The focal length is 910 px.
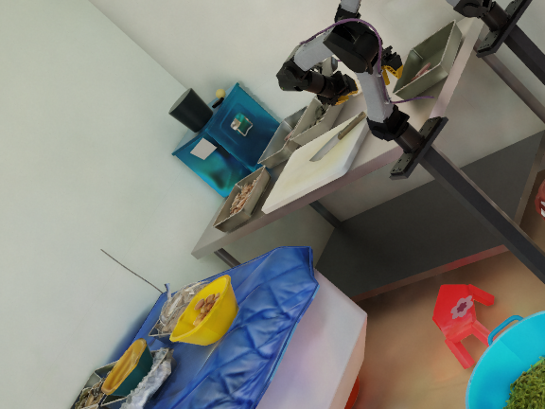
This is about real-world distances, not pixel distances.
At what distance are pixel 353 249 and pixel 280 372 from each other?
46.87 inches

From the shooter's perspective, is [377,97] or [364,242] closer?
[377,97]

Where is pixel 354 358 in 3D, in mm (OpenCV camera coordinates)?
(253, 475, 2800)

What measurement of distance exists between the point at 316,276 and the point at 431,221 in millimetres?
724

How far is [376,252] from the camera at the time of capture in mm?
3469

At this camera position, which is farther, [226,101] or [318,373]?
[226,101]

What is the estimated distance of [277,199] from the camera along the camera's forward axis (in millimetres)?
3069

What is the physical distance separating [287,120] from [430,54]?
82.3cm

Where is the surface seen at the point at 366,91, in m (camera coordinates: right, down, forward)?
(0.243, -0.292, 2.344)

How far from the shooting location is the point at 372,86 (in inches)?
91.14

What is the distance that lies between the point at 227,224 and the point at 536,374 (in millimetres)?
1276

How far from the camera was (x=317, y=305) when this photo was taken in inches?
106.36

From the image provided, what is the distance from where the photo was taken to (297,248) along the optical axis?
2.717m

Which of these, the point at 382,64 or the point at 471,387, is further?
the point at 382,64

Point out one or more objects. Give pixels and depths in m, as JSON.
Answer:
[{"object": "red stool", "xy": [455, 302], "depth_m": 2.896}, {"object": "yellow container", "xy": [184, 333], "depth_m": 2.590}, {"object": "white cutting board", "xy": [294, 172], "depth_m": 3.126}, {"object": "blue basin", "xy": [516, 356], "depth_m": 2.514}, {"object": "steel tray", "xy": [273, 158], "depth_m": 3.401}]

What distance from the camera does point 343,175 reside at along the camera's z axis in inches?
110.77

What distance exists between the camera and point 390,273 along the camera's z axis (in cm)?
325.9

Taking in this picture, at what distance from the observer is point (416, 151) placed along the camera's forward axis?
7.972 feet
